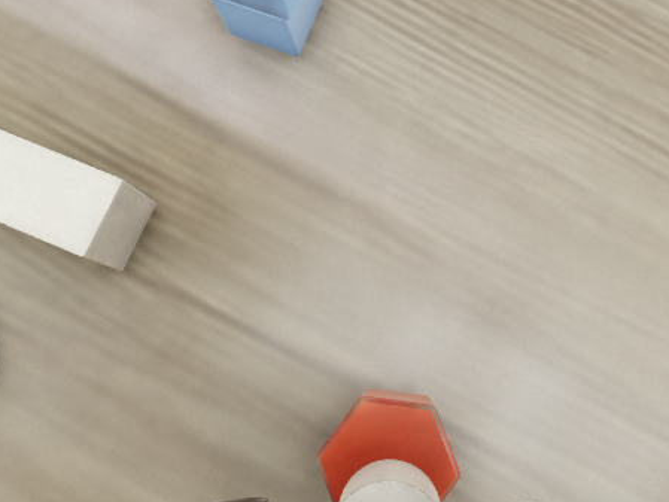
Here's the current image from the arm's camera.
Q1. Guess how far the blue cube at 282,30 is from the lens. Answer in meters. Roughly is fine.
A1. It's 0.21 meters away.

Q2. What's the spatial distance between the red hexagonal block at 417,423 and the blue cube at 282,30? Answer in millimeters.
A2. They're about 145 millimeters apart.

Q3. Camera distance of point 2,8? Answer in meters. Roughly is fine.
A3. It's 0.25 meters away.

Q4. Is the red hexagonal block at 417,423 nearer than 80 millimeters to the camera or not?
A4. No.

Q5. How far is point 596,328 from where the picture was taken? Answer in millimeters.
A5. About 200 millimeters from the camera.

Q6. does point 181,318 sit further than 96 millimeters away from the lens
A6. Yes.

